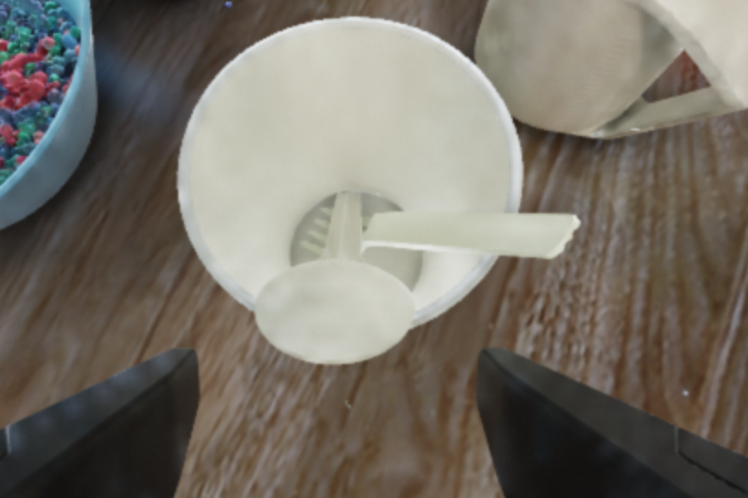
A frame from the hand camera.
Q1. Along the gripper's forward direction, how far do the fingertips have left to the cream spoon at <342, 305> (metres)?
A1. 0.022 metres.

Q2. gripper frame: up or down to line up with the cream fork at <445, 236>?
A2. Up.

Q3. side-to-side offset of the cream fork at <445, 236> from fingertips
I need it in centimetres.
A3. Right by 2.9 centimetres.

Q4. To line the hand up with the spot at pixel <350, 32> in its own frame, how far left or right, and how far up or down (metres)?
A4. Right by 0.004 metres; up by 0.066 metres.

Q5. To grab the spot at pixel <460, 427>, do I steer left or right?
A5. Right.

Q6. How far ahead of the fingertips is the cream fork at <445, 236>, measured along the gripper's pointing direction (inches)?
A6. 2.0 inches.

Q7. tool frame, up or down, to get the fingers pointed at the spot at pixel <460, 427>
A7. Down.

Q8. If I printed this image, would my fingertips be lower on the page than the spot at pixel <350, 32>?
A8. Yes.

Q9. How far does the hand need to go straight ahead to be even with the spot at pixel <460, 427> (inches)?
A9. 4.5 inches.

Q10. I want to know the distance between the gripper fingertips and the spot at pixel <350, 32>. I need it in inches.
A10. 3.9 inches.

